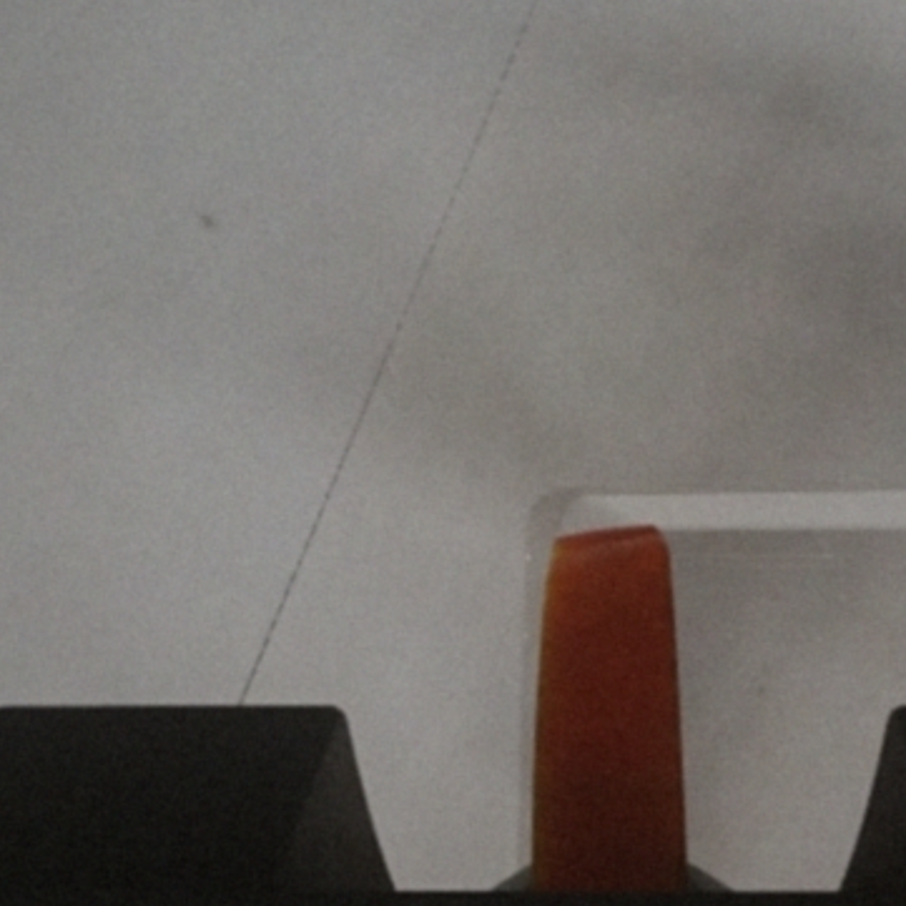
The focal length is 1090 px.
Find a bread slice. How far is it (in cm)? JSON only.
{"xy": [598, 739], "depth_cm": 13.4}
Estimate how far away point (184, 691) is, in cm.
37.9
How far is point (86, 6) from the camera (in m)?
0.458
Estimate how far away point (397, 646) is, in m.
0.352
